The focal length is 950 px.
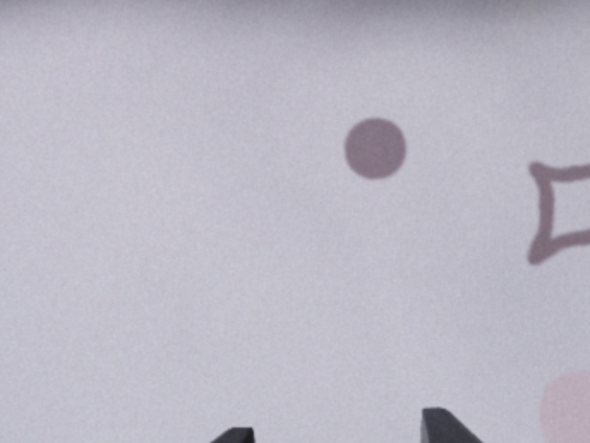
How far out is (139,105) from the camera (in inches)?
10.13

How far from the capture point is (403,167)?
0.247 metres

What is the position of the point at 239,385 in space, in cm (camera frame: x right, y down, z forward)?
(-1.4, 4.3, 24.7)

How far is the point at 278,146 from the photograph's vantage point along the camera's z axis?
0.252 m

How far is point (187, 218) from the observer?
25.3cm

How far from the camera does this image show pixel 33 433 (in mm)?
252

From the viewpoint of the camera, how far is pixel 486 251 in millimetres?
242

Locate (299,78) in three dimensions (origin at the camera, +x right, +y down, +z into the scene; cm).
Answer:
(0.2, -3.7, 25.3)

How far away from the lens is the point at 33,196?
25.8 cm

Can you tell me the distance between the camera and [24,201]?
259mm

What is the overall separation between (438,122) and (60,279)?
0.352 feet

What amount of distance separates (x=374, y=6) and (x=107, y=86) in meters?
0.074

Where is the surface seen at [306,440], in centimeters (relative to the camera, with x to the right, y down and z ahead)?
(0.3, 5.7, 24.3)

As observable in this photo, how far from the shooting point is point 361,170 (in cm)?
24.8
